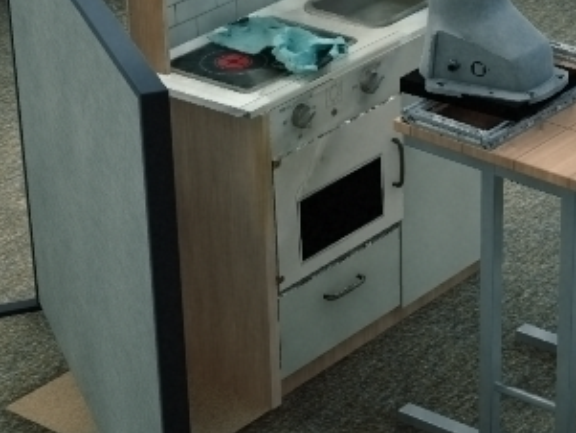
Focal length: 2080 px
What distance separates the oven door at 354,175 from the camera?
10.8 ft.
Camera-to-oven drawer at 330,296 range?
10.9 ft.
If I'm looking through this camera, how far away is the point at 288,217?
10.5 ft.
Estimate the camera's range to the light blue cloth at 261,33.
10.9 ft.
